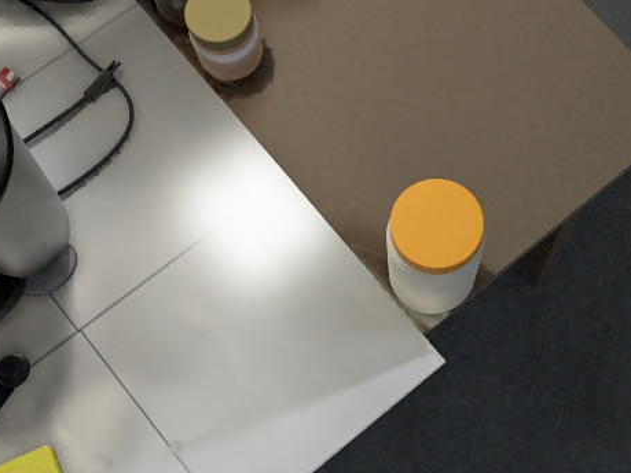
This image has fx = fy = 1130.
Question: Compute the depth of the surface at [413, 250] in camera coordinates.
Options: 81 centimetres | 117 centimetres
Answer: 117 centimetres

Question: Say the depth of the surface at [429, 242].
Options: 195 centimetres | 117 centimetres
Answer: 117 centimetres

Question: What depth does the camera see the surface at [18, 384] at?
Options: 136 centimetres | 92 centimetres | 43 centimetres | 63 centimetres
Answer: 136 centimetres

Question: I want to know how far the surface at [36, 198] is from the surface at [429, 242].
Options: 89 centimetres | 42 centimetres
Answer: 42 centimetres

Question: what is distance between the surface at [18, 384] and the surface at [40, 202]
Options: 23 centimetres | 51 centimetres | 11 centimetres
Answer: 23 centimetres

